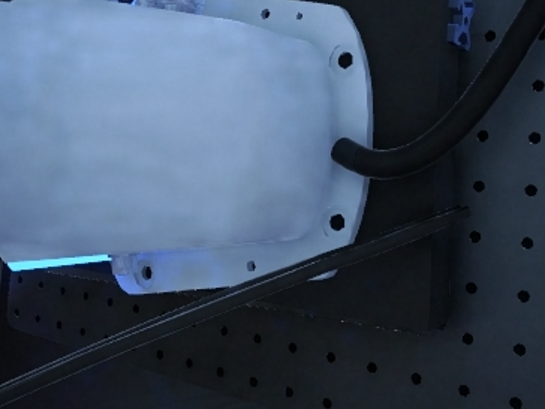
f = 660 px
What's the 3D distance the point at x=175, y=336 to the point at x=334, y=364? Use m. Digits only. 0.116
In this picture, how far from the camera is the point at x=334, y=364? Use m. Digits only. 0.364
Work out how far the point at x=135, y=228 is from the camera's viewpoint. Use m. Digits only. 0.297
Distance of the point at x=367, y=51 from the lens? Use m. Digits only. 0.314
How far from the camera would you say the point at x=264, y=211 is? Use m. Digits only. 0.298
